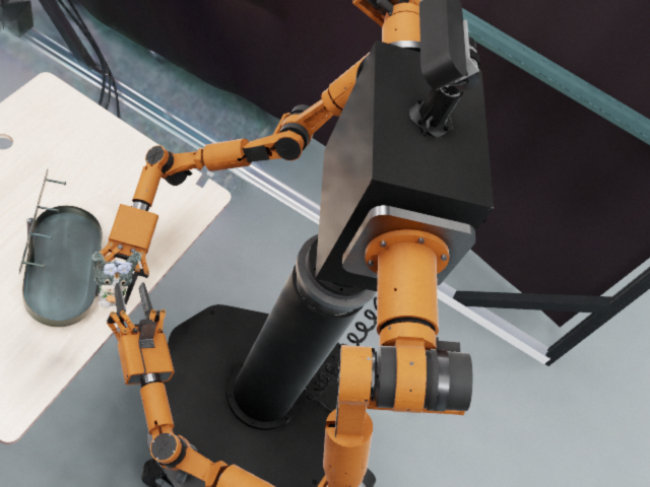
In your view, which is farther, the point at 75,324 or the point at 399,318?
the point at 75,324

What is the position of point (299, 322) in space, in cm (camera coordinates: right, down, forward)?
(-5.1, 15.4, 151.1)

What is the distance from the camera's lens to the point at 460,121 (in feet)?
3.740

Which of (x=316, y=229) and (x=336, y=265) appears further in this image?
(x=316, y=229)

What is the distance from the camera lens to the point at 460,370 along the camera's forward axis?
0.957 m

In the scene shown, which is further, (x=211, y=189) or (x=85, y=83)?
(x=85, y=83)

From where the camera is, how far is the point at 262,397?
1805 mm

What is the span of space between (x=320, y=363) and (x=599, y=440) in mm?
1449

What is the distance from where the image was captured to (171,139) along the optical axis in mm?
2834

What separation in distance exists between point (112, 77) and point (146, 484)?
1498mm

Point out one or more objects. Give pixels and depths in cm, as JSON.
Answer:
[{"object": "black peg rack", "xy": [69, 281], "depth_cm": 170.5}]

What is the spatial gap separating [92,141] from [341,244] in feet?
3.328

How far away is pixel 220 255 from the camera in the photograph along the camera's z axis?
8.629 feet

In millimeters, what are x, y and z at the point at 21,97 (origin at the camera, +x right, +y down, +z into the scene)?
(-762, -367, 1934)

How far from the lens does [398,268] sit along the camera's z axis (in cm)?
103.9

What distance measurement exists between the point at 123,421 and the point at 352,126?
1388mm

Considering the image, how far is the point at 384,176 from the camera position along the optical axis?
103.6 centimetres

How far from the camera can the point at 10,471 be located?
6.785 feet
